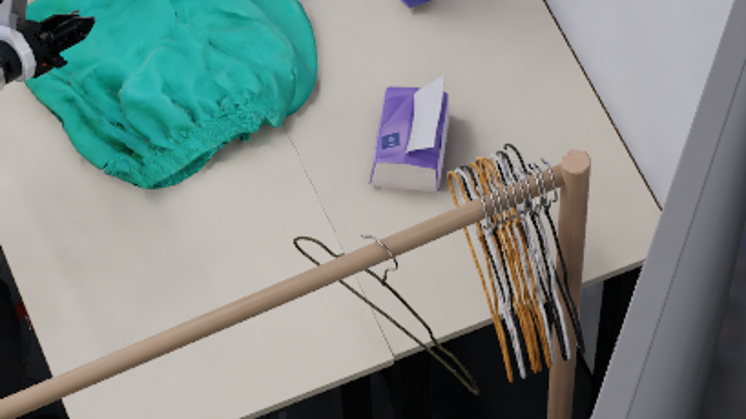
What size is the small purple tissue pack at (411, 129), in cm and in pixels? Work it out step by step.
Actual size ≈ 13.4 cm
Edges: (403, 189), (418, 87)
Size in the image = √((418 − 403)² + (189 − 87)²) = 103 px
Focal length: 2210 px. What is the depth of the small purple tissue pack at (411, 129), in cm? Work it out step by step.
Depth = focal length × actual size ÷ size in the image = 2210 × 13.4 ÷ 103 = 287.5 cm
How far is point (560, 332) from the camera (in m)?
2.540
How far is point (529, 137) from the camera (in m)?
2.897
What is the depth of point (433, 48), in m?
2.962
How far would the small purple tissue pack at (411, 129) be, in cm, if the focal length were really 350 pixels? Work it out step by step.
Depth = focal length × actual size ÷ size in the image = 350 × 13.4 ÷ 103 = 45.5 cm
